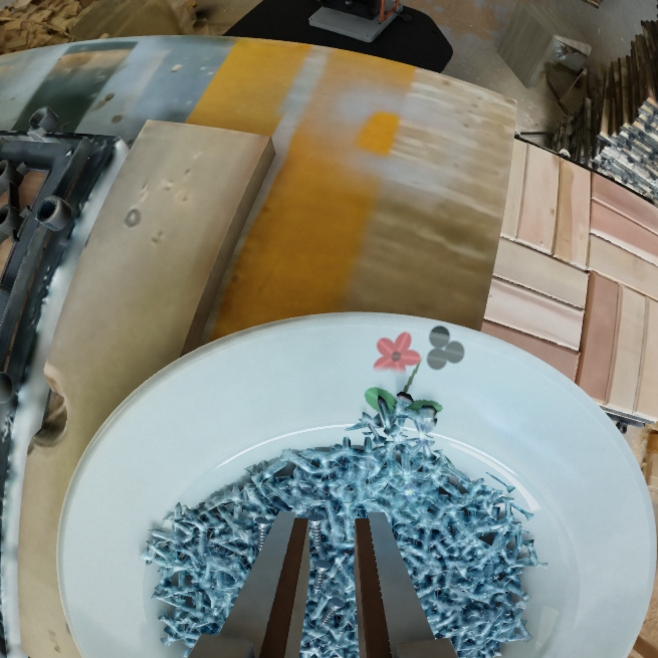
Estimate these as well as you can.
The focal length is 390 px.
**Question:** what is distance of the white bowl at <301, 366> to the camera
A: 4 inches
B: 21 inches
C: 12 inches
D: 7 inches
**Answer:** A

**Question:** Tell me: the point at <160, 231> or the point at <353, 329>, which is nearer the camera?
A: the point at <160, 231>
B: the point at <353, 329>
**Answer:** B

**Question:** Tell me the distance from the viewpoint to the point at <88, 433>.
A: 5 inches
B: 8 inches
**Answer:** A

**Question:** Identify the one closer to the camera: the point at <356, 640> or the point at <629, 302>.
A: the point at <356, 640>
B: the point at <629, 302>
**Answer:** A

